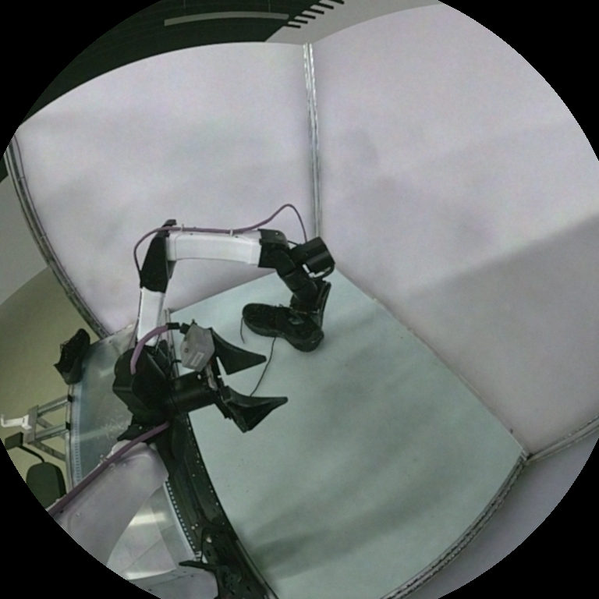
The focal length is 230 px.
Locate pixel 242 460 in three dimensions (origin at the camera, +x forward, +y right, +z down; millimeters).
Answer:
(429, -132, 377)

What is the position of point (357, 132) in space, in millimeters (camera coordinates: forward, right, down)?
(550, 178, -509)

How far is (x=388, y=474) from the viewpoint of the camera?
37.8 centimetres

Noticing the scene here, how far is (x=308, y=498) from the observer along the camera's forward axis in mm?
357

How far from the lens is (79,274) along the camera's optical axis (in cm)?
55.6

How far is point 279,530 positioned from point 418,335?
0.687 meters

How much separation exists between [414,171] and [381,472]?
2.371ft

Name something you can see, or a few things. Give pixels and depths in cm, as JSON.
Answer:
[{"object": "black shoe", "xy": [77, 352], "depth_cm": 59.5}]

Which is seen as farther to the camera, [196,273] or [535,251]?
[196,273]

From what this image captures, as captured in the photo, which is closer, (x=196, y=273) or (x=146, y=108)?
(x=146, y=108)

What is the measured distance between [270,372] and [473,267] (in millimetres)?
599

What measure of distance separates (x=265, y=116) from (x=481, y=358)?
3.306 feet

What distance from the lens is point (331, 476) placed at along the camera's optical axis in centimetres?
39.4

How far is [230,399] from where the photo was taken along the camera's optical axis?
0.234 m

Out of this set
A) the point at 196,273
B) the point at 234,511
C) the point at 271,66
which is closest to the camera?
the point at 234,511

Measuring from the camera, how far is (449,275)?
1.637ft

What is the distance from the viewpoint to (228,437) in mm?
472

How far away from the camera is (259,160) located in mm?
693
